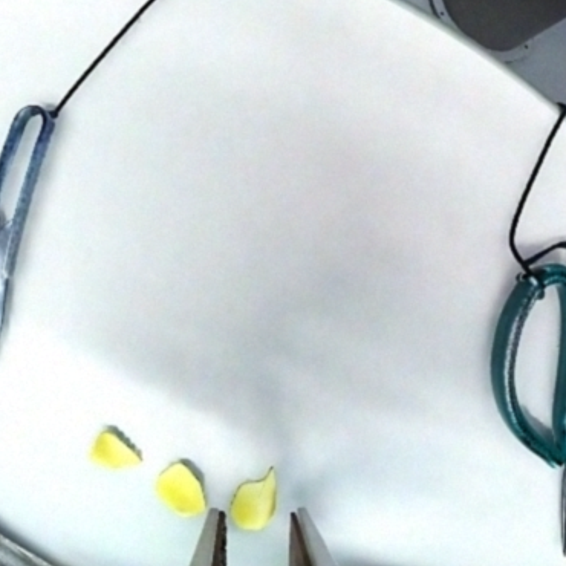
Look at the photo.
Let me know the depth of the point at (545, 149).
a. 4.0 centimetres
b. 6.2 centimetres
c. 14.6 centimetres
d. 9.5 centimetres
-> c
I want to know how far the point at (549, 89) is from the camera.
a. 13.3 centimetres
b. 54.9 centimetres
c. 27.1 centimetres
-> b
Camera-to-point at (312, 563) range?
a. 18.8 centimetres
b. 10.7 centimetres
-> b
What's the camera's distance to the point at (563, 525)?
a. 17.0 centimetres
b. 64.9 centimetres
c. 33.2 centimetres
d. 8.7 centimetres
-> a
